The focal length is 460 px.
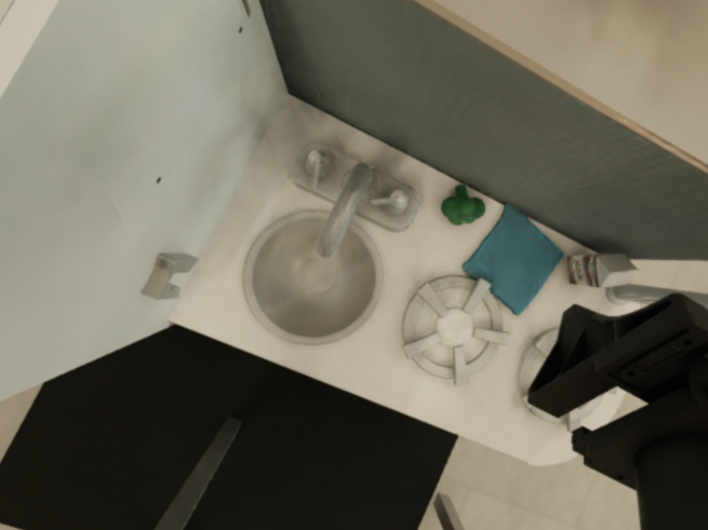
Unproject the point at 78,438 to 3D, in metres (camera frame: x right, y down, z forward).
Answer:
(-0.515, 0.338, 1.051)

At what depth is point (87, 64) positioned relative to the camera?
0.227 metres

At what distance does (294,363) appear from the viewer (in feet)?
1.860

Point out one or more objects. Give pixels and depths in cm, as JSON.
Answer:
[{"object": "spout", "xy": [356, 188], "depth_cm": 40.3}, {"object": "sink bowl", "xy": [302, 295], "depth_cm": 61.8}, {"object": "blue cloth", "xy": [523, 270], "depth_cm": 56.3}]

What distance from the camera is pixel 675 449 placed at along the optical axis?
0.554 ft

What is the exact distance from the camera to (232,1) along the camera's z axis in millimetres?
321

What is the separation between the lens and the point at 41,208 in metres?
0.252

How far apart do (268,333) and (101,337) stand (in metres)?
0.189

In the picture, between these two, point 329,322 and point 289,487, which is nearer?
point 329,322

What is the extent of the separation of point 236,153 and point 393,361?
0.294 meters

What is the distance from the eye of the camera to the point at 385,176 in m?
0.550

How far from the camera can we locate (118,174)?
301 millimetres

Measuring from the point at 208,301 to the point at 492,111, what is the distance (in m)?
0.380

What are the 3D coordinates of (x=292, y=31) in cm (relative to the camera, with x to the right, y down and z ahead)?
(-4.5, -19.3, 39.1)

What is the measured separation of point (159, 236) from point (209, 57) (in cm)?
15.3

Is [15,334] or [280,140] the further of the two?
[280,140]

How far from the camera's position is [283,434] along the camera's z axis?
1.059m

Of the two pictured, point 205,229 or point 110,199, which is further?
point 205,229
